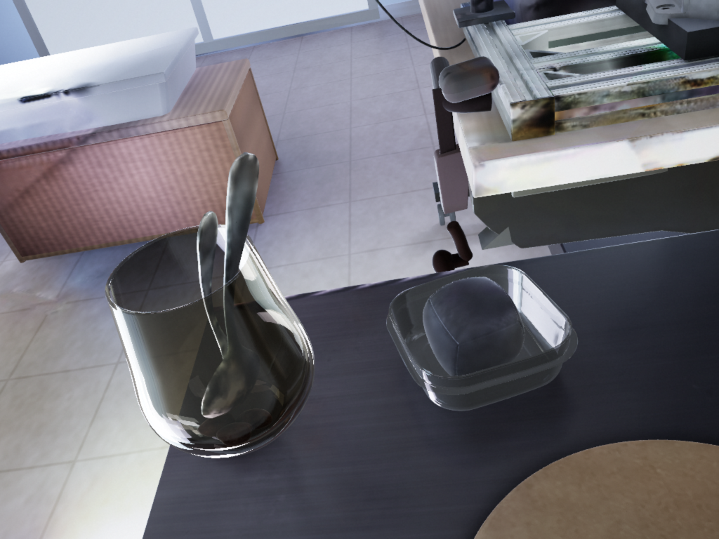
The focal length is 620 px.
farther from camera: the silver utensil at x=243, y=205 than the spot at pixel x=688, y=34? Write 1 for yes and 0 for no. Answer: 0
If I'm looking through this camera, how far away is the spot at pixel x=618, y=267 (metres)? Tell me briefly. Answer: 0.394 m.
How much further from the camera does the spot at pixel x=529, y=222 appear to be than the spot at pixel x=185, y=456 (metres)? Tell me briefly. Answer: I'd say 0.288 m.
